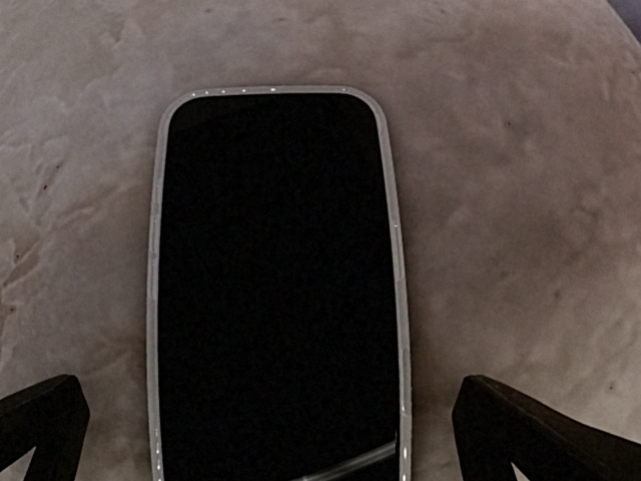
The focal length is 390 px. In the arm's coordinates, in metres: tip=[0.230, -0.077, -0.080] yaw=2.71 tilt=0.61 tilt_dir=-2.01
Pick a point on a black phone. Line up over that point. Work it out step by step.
Black phone: at (322, 421)
Spot straight below the gripper: (267, 400)
Error right in the picture ≈ 0.015 m
Error up in the picture ≈ -0.006 m
Picture right, in the arm's axes = (cos(yaw), sin(yaw)) = (cos(2.71), sin(2.71)) = (-0.908, 0.418)
Picture up, in the arm's axes = (-sin(yaw), cos(yaw)) = (-0.418, -0.908)
Move = error right × picture right + error up × picture up = 0.015 × (-0.908, 0.418) + (-0.006) × (-0.418, -0.908) = (-0.011, 0.012) m
New position = tip + move = (0.230, -0.077) + (-0.011, 0.012) = (0.219, -0.065) m
Length of the move = √((-0.011)² + 0.012²) = 0.016 m
Lined up to begin with (within 0.02 m)? 0.016 < 0.02, so yes
